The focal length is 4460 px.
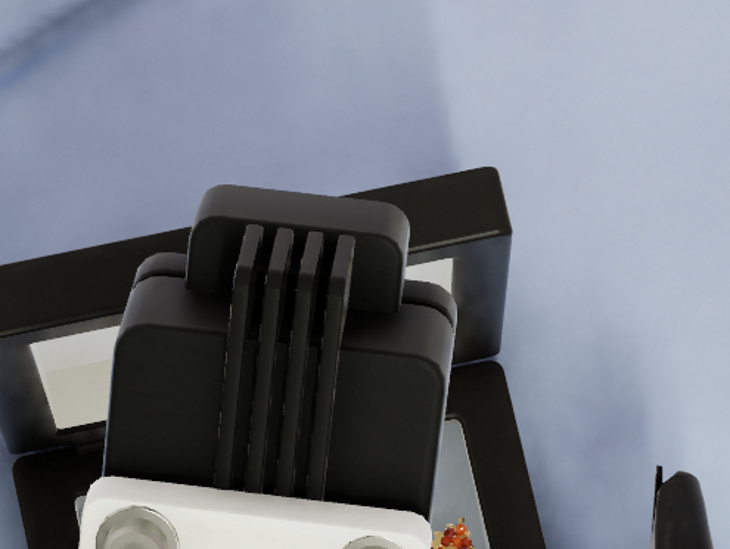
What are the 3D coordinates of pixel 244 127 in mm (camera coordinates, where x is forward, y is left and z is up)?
(644, 17, 21)

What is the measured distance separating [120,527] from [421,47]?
0.20m

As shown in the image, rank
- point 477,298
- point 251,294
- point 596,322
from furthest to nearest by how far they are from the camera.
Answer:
point 596,322 → point 477,298 → point 251,294

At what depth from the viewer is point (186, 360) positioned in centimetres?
46.3

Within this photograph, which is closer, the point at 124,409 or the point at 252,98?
the point at 124,409

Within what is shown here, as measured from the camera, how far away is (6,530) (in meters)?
0.63

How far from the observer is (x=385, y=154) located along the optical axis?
2.107 feet

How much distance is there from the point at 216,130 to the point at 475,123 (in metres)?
0.04

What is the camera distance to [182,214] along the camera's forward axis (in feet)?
2.10

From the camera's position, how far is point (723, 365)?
631mm

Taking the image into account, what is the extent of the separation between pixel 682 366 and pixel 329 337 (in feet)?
0.59

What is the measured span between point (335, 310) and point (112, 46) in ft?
0.65

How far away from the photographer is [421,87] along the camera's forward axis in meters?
0.64

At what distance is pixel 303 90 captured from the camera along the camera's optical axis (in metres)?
0.65

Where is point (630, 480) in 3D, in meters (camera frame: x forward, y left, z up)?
(0.630, -0.038, -0.029)

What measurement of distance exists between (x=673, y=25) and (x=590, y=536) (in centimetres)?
7.6

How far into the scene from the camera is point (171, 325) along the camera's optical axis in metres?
0.46

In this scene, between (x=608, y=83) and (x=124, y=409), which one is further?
(x=608, y=83)

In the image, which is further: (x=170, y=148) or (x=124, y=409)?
(x=170, y=148)

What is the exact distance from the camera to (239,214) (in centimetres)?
47.0

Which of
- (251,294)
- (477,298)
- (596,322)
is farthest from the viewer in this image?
(596,322)

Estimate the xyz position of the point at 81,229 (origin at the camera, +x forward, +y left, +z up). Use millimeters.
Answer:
(640, 41, 6)

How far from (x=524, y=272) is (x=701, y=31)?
1.79 inches
